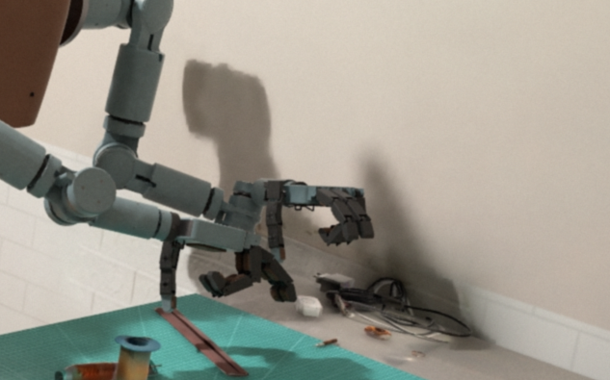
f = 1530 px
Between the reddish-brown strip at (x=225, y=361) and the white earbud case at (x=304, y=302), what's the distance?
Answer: Around 0.33 m.
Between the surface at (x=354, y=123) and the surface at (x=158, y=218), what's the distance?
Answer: Around 0.67 m.
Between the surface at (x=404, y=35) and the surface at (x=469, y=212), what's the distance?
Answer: Around 0.32 m.
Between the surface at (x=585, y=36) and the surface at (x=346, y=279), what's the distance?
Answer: Around 0.59 m.
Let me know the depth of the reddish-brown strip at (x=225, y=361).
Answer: About 2.19 m from the camera.
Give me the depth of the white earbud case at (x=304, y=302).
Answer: Approximately 2.50 m.
